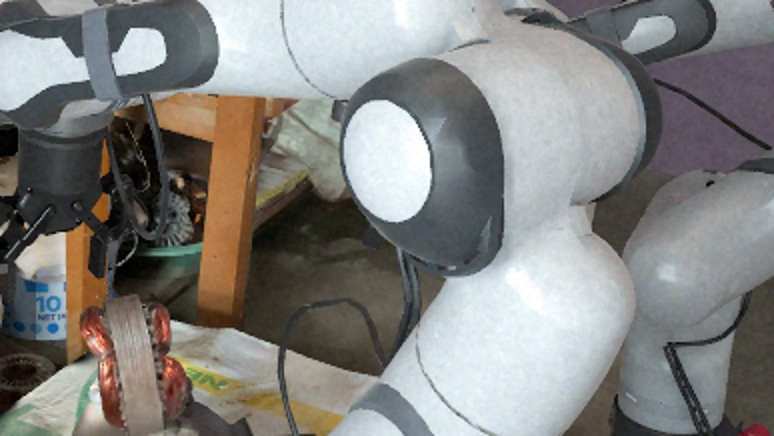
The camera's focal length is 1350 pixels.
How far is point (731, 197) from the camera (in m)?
1.32
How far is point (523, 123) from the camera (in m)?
0.73
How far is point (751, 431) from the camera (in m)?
1.45
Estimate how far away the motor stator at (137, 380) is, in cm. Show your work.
Real size ≈ 14.7 cm
Endpoints: (110, 300), (155, 433)
Apparent size = √((155 − 110)² + (433 − 300)²) = 140 px
Distance = focal length × real size / apparent size = 1350 × 14.7 / 140 = 141.8 cm
